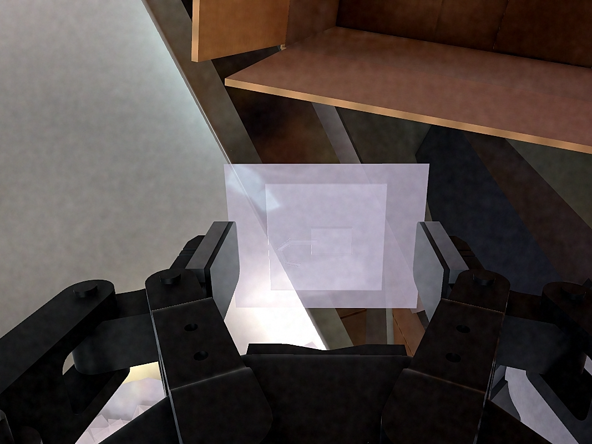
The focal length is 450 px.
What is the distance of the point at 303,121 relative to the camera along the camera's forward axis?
1147 millimetres

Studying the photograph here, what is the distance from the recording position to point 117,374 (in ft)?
0.366

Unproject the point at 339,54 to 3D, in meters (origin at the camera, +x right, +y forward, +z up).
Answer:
(0.031, 0.320, 0.119)

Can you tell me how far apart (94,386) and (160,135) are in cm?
29.5

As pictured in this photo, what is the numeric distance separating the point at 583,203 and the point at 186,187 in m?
1.102

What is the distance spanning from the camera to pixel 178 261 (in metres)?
0.133

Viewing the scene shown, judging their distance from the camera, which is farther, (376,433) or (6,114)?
(6,114)

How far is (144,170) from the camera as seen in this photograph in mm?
390

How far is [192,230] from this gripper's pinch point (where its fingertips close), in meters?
0.274

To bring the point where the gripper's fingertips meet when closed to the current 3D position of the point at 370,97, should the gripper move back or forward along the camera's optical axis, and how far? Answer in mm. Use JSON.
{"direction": "forward", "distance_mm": 51}

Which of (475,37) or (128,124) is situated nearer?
(128,124)

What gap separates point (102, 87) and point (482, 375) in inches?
14.52

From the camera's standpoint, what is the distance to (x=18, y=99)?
0.379 meters

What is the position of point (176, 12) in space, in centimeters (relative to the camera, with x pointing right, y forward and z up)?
(-9.7, 37.2, 17.0)

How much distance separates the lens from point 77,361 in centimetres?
10.9

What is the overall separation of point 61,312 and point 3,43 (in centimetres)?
35.2

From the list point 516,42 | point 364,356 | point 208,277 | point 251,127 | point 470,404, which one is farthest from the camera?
point 251,127

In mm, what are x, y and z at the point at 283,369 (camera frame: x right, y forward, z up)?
(-2, 82, -27)

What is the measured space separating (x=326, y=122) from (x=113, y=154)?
36.5cm

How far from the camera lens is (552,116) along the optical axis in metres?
0.225

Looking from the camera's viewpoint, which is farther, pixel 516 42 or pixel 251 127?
pixel 251 127

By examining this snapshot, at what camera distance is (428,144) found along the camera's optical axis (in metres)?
1.052

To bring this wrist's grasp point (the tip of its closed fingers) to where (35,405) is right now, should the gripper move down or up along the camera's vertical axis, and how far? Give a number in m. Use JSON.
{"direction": "down", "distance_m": 0.024}

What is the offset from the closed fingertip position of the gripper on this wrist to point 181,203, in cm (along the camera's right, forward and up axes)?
(-11.0, 24.4, 2.5)

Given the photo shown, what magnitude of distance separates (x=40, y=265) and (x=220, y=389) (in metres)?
0.454

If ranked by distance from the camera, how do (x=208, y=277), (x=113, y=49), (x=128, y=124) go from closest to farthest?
1. (x=208, y=277)
2. (x=113, y=49)
3. (x=128, y=124)

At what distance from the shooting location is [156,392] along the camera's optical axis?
0.501 m
